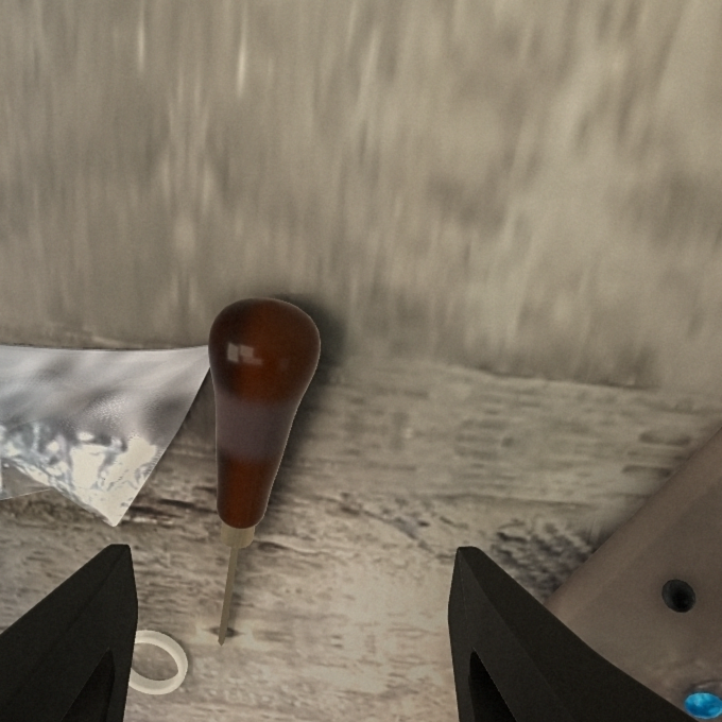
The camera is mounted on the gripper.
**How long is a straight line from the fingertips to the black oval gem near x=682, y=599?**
about 10.4 cm

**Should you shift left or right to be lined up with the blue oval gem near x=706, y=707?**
right

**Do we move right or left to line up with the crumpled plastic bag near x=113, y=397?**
left

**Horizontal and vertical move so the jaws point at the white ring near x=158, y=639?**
4.0 cm left, 8.7 cm down

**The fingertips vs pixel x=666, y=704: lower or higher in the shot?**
higher

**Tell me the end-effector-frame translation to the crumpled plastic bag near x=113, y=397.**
4.5 cm left, 1.3 cm down, 7.5 cm forward

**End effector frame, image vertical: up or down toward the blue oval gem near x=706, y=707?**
down

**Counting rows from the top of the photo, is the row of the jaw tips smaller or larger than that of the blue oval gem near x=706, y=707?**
smaller

